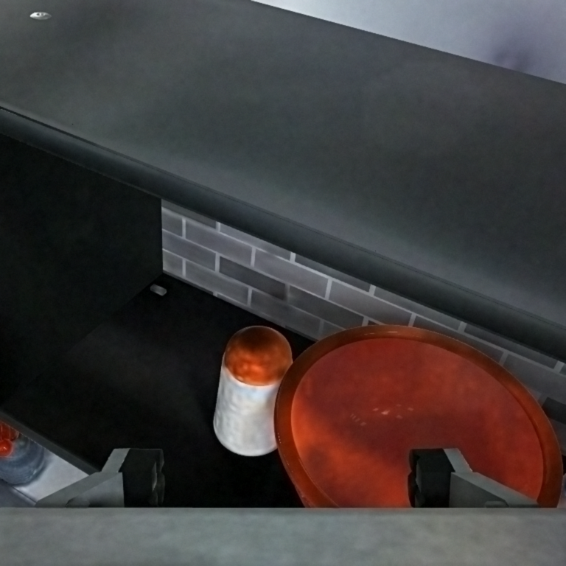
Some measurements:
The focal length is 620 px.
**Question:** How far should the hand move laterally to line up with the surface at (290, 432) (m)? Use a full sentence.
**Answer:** To line the gripper up with the surface at (290, 432), it needs to move 0.002 meters right.

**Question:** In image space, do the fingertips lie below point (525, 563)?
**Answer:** No.

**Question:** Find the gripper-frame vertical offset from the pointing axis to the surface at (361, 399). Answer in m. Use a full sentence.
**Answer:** The up/down offset of the surface at (361, 399) from the tool axis, in the end effector's frame, is 0.014 meters down.

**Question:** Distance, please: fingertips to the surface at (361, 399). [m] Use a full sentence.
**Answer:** The straight-line distance between the gripper tips and the surface at (361, 399) is 0.096 meters.

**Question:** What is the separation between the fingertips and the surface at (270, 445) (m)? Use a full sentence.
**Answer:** The Euclidean distance from the gripper fingertips to the surface at (270, 445) is 0.081 meters.

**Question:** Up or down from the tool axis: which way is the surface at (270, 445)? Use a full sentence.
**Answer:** For pointing at the surface at (270, 445), the required vertical shift in the tool frame is down.

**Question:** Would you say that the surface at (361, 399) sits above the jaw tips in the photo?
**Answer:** Yes.

